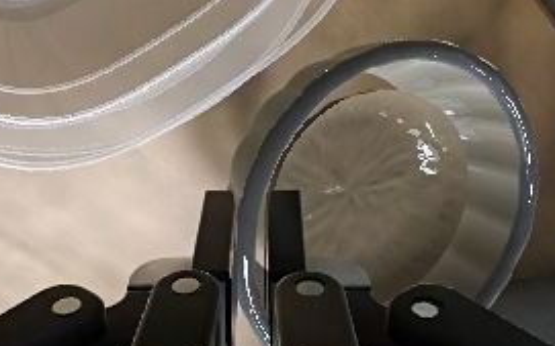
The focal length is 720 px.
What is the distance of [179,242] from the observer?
18.6 cm

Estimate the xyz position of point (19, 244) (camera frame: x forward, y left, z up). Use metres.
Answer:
(0.169, 0.061, -0.017)

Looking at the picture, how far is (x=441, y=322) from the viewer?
113mm

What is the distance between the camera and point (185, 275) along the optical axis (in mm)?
125

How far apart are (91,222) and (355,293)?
0.245ft

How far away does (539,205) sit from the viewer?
23.2cm

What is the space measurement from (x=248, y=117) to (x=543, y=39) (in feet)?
0.305

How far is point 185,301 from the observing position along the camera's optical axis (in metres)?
0.118

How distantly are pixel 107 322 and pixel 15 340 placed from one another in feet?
0.055

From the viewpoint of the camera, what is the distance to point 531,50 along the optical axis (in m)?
0.208

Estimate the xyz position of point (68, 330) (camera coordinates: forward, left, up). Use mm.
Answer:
(111, 32, -24)

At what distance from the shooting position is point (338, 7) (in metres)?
0.179

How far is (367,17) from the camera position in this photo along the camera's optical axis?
18.3 cm

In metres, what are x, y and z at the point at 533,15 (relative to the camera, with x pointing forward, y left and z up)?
(0.204, -0.073, 0.045)

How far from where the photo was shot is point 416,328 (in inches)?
4.42
